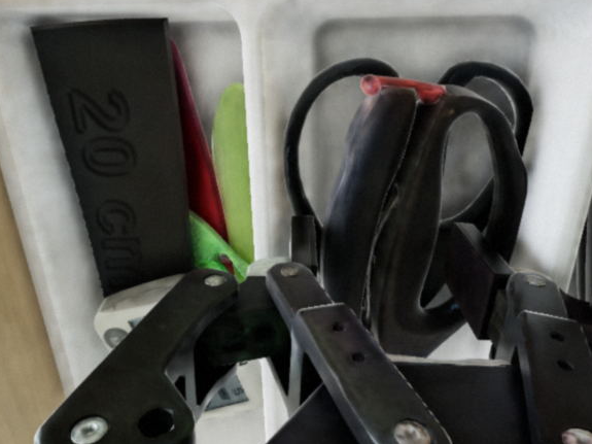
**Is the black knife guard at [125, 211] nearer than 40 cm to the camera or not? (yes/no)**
Yes

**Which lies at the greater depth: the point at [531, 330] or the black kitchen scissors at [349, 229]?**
black kitchen scissors at [349, 229]

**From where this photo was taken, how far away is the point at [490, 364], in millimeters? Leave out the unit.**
96

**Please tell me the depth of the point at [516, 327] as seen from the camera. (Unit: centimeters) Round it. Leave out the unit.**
10

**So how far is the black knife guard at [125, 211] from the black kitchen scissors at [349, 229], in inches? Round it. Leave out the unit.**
4

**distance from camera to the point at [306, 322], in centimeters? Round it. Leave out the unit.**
9

